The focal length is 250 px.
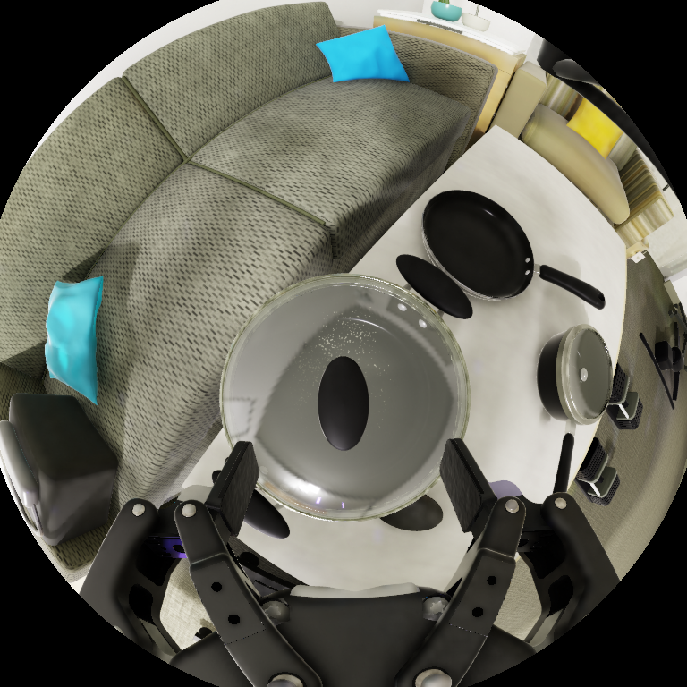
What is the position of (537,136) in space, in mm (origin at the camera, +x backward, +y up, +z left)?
(-531, 815, -762)

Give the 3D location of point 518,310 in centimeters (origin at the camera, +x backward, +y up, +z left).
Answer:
(-33.5, 5.2, -28.1)

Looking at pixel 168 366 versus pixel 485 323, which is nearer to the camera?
pixel 485 323

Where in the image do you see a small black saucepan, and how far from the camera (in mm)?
(552, 349), 280 mm

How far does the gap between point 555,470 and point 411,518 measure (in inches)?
10.88

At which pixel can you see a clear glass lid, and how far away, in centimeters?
[343, 394], 15.7 centimeters

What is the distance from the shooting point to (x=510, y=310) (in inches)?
13.17

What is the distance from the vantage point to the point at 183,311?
378mm

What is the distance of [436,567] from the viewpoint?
259 mm

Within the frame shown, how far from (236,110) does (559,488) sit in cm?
108.5

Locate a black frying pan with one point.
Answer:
[474, 236]

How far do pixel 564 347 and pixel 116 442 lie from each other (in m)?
0.78

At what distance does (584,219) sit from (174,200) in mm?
1035

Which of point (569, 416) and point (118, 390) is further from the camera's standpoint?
point (118, 390)

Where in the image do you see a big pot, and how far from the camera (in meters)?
[411, 266], 0.238 meters

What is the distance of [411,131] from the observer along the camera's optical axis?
471 mm

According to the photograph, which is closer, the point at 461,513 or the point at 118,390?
the point at 461,513

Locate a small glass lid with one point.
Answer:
(585, 349)

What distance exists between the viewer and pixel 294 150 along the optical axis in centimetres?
44.9

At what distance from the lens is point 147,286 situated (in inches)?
15.26

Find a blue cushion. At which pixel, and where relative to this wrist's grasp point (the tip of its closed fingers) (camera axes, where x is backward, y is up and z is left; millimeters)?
[343, 63], offset (-348, 978, 4)

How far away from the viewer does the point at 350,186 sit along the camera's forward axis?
428 mm

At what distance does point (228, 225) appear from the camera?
41.1 centimetres
